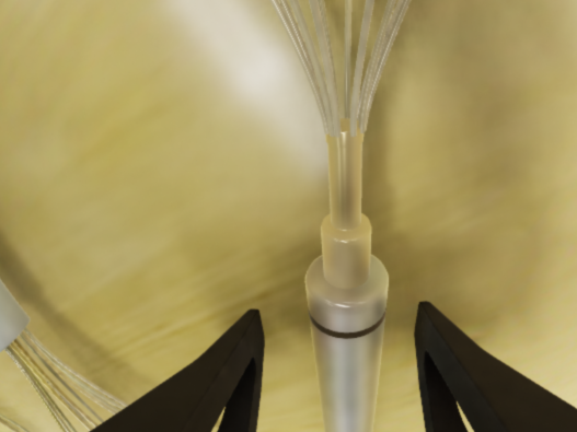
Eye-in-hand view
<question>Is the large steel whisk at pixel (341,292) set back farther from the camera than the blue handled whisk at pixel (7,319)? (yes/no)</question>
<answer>no</answer>
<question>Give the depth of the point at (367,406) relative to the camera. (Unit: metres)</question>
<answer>0.106 m</answer>
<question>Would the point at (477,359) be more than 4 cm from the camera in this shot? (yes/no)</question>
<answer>yes</answer>
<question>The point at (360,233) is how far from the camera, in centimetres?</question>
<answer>7.4 cm</answer>
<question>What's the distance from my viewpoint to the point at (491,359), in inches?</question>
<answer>2.6 in</answer>
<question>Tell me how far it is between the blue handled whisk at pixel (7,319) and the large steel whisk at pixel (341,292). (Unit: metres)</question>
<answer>0.122 m</answer>
